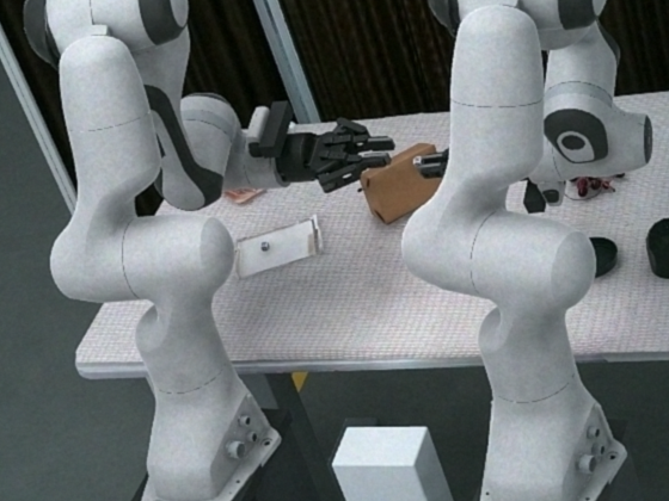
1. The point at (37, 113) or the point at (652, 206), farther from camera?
the point at (37, 113)
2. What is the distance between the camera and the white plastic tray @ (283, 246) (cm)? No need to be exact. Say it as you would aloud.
three hundred fifteen centimetres
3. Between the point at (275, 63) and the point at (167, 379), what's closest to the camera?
the point at (167, 379)
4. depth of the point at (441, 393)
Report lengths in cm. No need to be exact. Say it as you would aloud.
three hundred eighty-three centimetres
